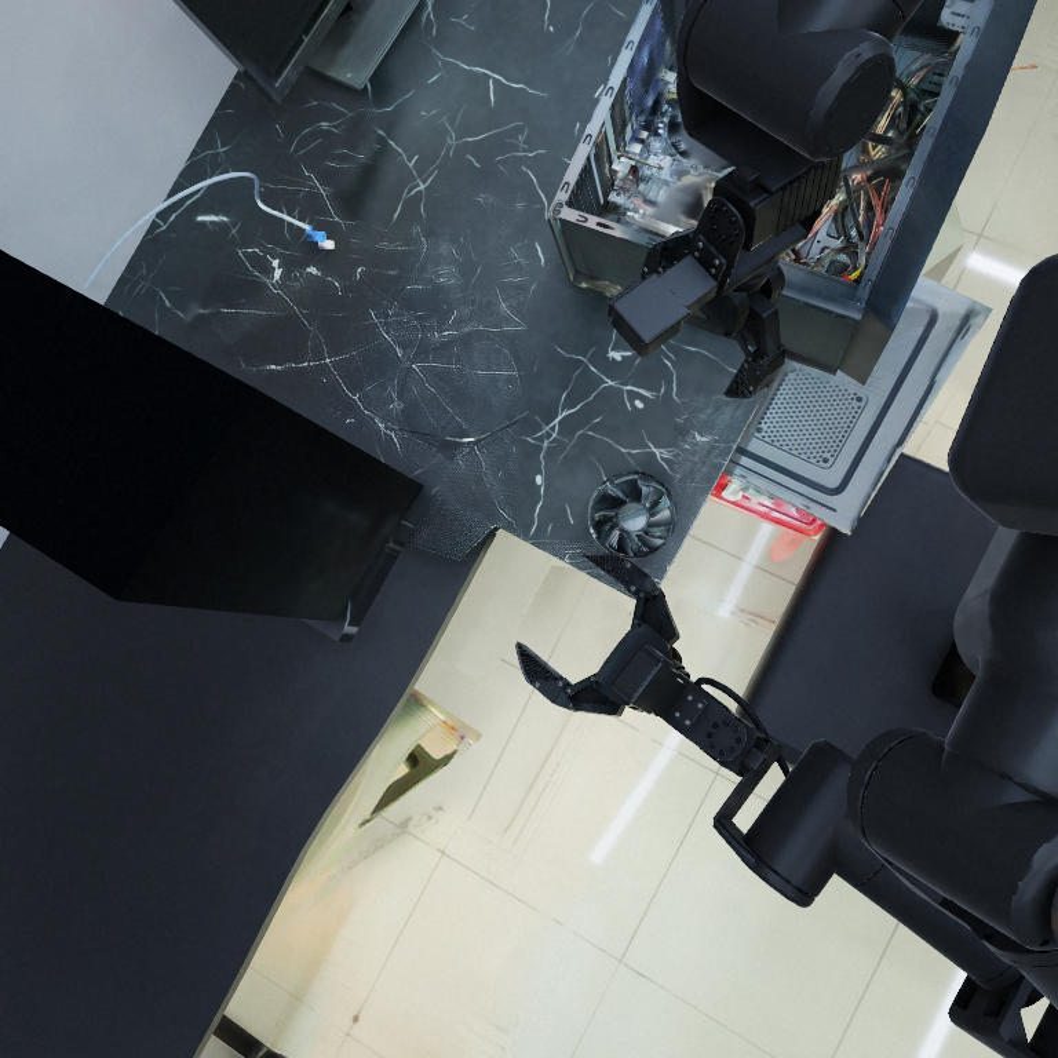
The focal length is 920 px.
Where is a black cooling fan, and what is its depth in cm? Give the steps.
Position in the image: (642, 520)
Edges: (591, 499), (673, 529)
Span in pixels = sqrt((673 - 591)^2 + (529 - 499)^2) = 87 px
Physical span ≈ 9.8 cm
Distance from the camera = focal length * physical span / span in pixels = 920 * 9.8 / 87 = 103.6 cm
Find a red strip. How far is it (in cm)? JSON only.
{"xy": [777, 517], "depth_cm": 139.5}
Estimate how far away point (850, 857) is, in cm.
74.9
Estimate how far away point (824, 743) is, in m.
0.781
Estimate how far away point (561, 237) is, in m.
1.031
